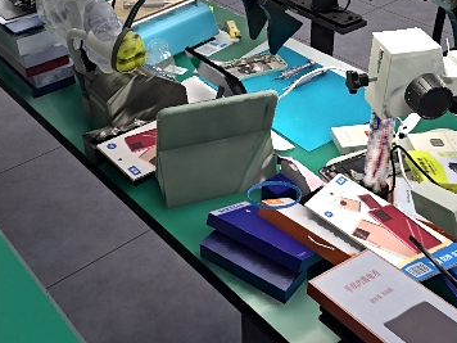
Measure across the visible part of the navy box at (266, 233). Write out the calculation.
Physical size ≈ 14.9 cm
Edges: (219, 209), (318, 261)
Apparent size = √((318 − 219)² + (261 − 209)²) = 112 px
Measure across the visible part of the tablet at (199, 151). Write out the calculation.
Physical size ≈ 17.8 cm
Edges: (155, 160), (271, 139)
Apparent size = √((271 − 155)² + (160 − 139)²) = 118 px
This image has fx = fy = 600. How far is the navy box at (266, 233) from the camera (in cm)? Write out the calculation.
Distance = focal length × physical size / apparent size = 600 × 14.9 / 112 = 79.8 cm
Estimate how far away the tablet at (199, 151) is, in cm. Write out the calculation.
Distance = focal length × physical size / apparent size = 600 × 17.8 / 118 = 90.5 cm
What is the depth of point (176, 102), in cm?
105.2
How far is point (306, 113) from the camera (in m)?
1.090
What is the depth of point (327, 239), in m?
0.751
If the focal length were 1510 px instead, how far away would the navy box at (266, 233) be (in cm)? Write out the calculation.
Distance = focal length × physical size / apparent size = 1510 × 14.9 / 112 = 200.9 cm
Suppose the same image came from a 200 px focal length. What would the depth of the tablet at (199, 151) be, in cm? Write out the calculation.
Distance = focal length × physical size / apparent size = 200 × 17.8 / 118 = 30.2 cm
